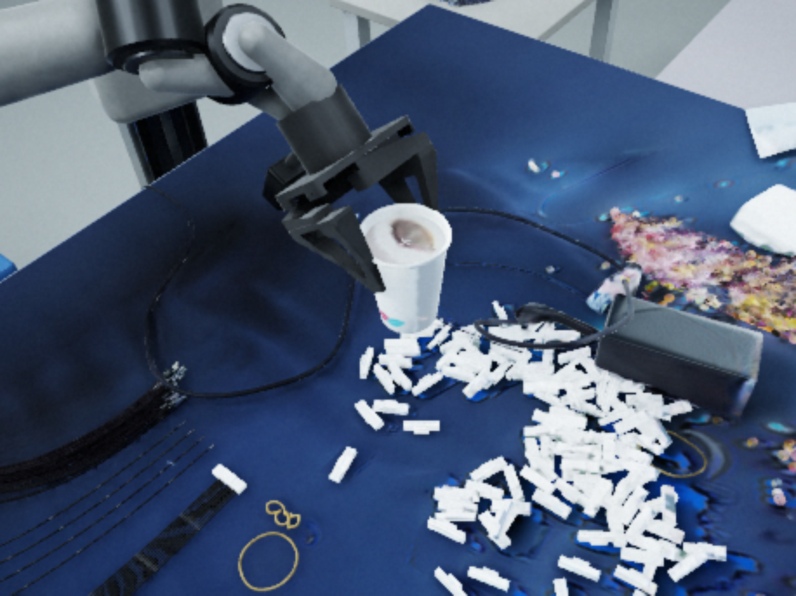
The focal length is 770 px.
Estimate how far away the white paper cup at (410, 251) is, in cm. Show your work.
True span ≈ 10.2 cm
Endpoints: (400, 203), (427, 326)
Span in pixels = √((427 - 400)² + (326 - 203)²) = 126 px
Depth = focal length · true span / span in pixels = 770 · 10.2 / 126 = 62.3 cm
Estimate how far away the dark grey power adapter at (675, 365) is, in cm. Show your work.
True span ≈ 7.4 cm
Endpoints: (667, 397), (691, 313)
Span in pixels = √((691 - 667)² + (397 - 313)²) = 87 px
Depth = focal length · true span / span in pixels = 770 · 7.4 / 87 = 65.5 cm
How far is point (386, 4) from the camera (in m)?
1.41
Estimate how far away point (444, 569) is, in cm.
55.4
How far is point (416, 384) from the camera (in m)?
0.67
